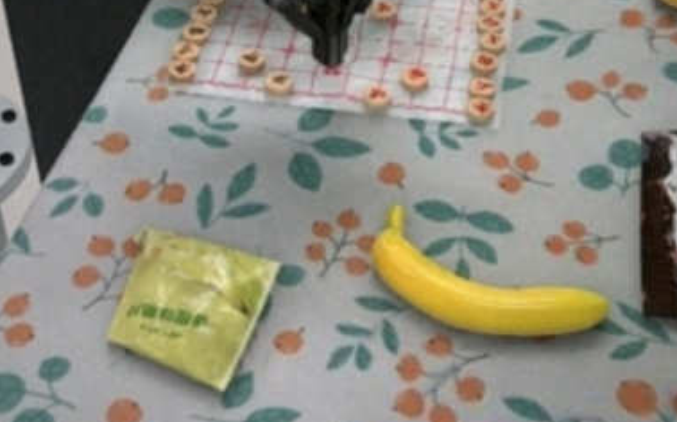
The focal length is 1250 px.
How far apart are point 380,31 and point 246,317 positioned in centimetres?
37.2

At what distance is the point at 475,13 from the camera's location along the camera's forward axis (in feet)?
3.872

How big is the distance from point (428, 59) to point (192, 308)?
36.5 cm

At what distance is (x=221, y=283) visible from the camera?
35.74 inches

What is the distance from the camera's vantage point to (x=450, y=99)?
109.0 centimetres

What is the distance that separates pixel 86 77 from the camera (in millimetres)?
1530

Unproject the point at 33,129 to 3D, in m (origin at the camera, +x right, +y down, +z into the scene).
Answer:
(-0.401, -0.107, 1.619)

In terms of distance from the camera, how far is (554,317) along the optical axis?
891 mm

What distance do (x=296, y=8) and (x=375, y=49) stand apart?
0.184m

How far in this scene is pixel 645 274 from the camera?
941mm

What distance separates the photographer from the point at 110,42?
4.852 ft

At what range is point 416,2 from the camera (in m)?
1.189

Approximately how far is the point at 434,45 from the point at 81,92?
22.75 inches

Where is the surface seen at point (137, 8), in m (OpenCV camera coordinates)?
(-0.250, -0.253, 1.532)
